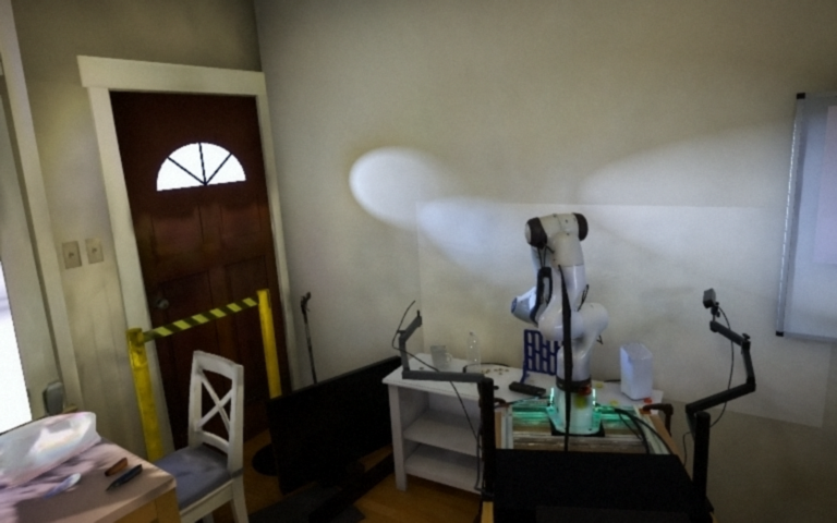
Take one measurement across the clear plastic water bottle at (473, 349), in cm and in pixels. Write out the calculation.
Physical span ≈ 17.7 cm
Edge pixels: (473, 334), (473, 370)
Span in the image = 370 - 334 = 36 px
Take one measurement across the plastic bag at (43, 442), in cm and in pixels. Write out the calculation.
Physical span ≈ 16.3 cm
Edge pixels: (35, 421), (53, 467)
Span in the image = √((53 - 35)² + (467 - 421)²) = 49 px
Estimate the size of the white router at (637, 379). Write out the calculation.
Physical span ≈ 23.9 cm
Edge pixels: (637, 343), (637, 400)
Span in the image = 400 - 343 = 57 px
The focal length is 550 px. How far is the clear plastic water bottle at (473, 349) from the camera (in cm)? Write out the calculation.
Distance = focal length · physical span / span in the image = 550 · 17.7 / 36 = 270.4 cm
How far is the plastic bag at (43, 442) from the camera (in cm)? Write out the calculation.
Distance = focal length · physical span / span in the image = 550 · 16.3 / 49 = 183.0 cm
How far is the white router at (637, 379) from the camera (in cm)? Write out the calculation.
Distance = focal length · physical span / span in the image = 550 · 23.9 / 57 = 230.6 cm
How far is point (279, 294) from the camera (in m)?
3.510
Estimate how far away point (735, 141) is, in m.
2.072
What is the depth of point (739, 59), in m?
2.008
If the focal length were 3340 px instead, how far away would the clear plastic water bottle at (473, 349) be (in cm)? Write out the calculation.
Distance = focal length · physical span / span in the image = 3340 · 17.7 / 36 = 1642.2 cm
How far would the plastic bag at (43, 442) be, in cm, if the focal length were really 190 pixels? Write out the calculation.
Distance = focal length · physical span / span in the image = 190 · 16.3 / 49 = 63.2 cm
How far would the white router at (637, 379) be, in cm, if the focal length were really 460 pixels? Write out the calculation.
Distance = focal length · physical span / span in the image = 460 · 23.9 / 57 = 192.9 cm
